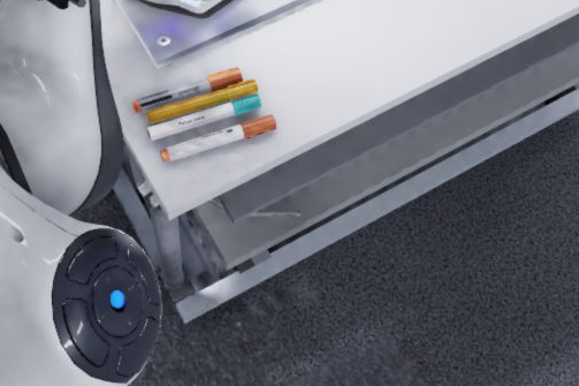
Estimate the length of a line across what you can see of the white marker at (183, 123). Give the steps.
Physical span ≈ 10.6 cm
Edge pixels: (148, 134), (233, 108)
Span in pixels = √((233 − 148)² + (134 − 108)²) = 89 px
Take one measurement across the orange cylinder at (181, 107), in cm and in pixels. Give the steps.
Physical span ≈ 10.2 cm
Edge pixels: (146, 118), (227, 94)
Span in pixels = √((227 − 146)² + (118 − 94)²) = 84 px
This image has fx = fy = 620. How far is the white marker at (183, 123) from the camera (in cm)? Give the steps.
Distance = focal length × physical span / span in pixels = 620 × 10.6 / 89 = 73.8 cm
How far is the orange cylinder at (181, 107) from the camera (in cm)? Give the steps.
Distance = focal length × physical span / span in pixels = 620 × 10.2 / 84 = 75.3 cm
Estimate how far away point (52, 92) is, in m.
0.34
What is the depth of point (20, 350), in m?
0.26
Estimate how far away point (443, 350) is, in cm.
139.5
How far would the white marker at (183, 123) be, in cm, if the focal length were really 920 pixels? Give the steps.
Distance = focal length × physical span / span in pixels = 920 × 10.6 / 89 = 109.6 cm
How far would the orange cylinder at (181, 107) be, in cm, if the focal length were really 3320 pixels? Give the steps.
Distance = focal length × physical span / span in pixels = 3320 × 10.2 / 84 = 403.1 cm
